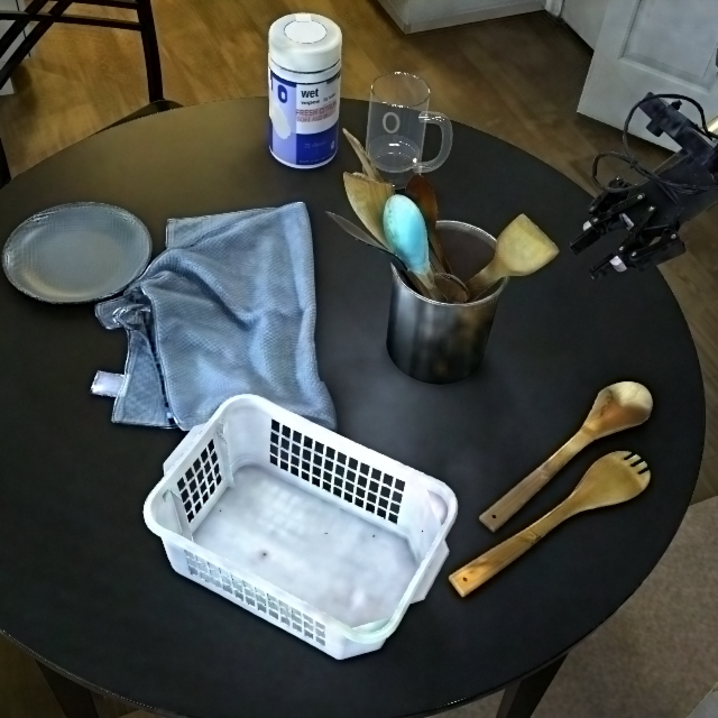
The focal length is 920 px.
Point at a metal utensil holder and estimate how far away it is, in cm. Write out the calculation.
Location: (441, 359)
Edges: (388, 320), (490, 332)
Span in the image = sqrt((490 - 388)^2 + (332 - 320)^2) = 103 px
True span: about 12.9 cm
Distance from the camera = focal length * true span / span in the image = 920 * 12.9 / 103 = 115.2 cm
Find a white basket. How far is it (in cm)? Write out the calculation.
Location: (252, 555)
Edges: (171, 453), (428, 591)
Span in the image = sqrt((428 - 171)^2 + (591 - 453)^2) = 292 px
True span: about 30.0 cm
Distance from the camera = focal length * true span / span in the image = 920 * 30.0 / 292 = 94.5 cm
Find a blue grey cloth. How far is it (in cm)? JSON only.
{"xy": [218, 313], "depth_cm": 122.7}
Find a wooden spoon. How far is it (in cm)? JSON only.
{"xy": [631, 404], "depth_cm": 117.4}
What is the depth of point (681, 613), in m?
1.817
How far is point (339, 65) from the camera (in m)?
1.343
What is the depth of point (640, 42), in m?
2.588
